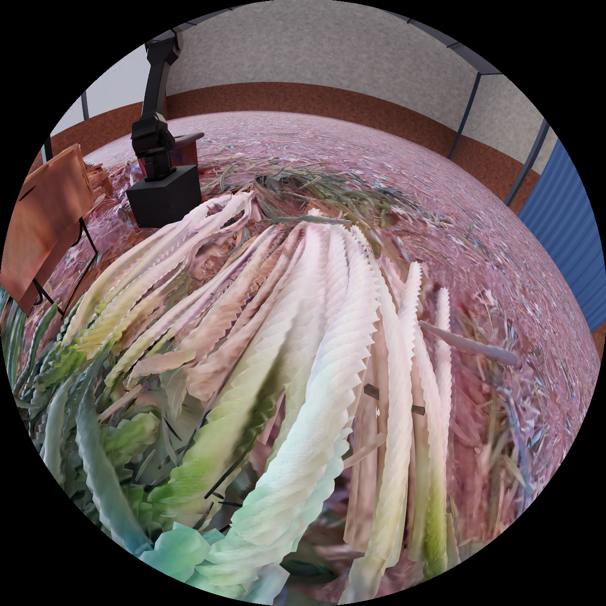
(1) How far is the spot at pixel column 426, row 415 from me, looking through this camera?
Solution: About 20.2cm.
(2) Report the point-to-point distance between the spot at pixel column 266, row 345 and the brown leek at column 203, row 377.
Solution: About 6.3cm.
(3) Length of the straight line joining the leafy plant at column 119, row 439 and the spot at pixel column 426, row 415?
Solution: About 31.7cm.
(4) Which would the camera see as farther away: the leafy plant at column 119, row 439 or the large leek at column 277, row 489?
Solution: The leafy plant.
(5) How distant is the spot at pixel column 326, row 408 from the spot at pixel column 287, row 220?
Solution: About 34.2cm.
(6) Q: distance between the spot at pixel column 380, row 495 and the large leek at column 277, row 489?
Solution: About 10.5cm.
(7) Estimate the camera's range to the spot at pixel column 266, row 345.
Solution: About 18.1cm.
(8) Figure out whether the spot at pixel column 419, row 417 or the spot at pixel column 326, row 408 is nearer the camera.
Solution: The spot at pixel column 326, row 408.
